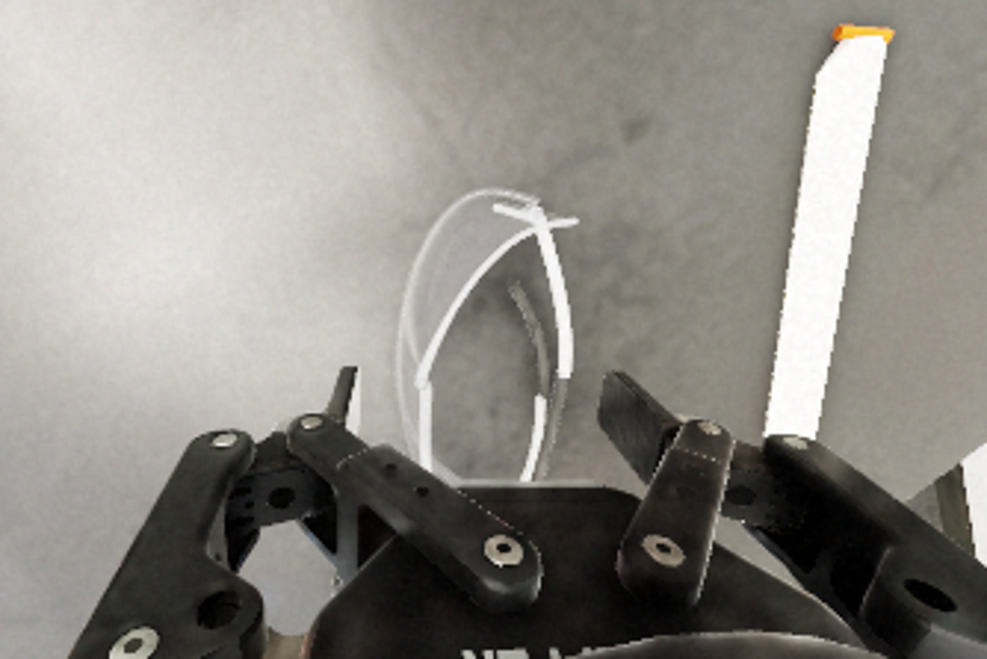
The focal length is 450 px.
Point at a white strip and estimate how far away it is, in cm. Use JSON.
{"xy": [834, 149], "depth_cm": 17.9}
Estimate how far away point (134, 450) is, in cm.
21.2
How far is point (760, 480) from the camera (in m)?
0.110
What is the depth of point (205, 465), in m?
0.093
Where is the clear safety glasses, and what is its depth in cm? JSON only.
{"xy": [462, 231], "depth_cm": 15.8}
